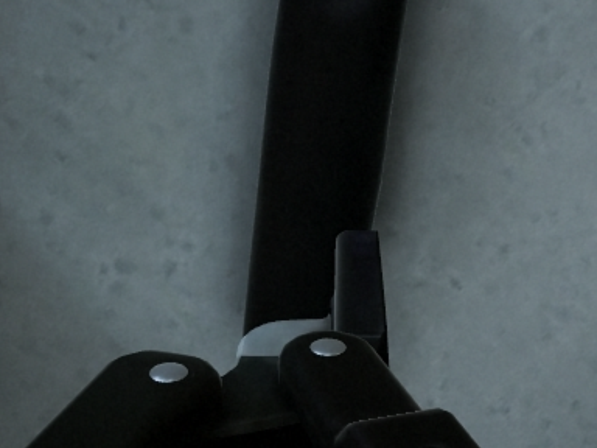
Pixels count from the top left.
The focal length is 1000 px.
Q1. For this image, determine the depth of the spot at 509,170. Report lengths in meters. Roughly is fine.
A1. About 0.23 meters.

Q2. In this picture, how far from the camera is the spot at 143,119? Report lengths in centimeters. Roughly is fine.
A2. About 23 centimeters.

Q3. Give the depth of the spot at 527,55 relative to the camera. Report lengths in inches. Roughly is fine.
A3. About 9 inches.

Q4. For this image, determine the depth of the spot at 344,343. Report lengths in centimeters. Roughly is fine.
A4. About 12 centimeters.

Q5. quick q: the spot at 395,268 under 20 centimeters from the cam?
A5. Nope.

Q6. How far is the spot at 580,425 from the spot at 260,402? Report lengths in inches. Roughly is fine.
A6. About 7 inches.

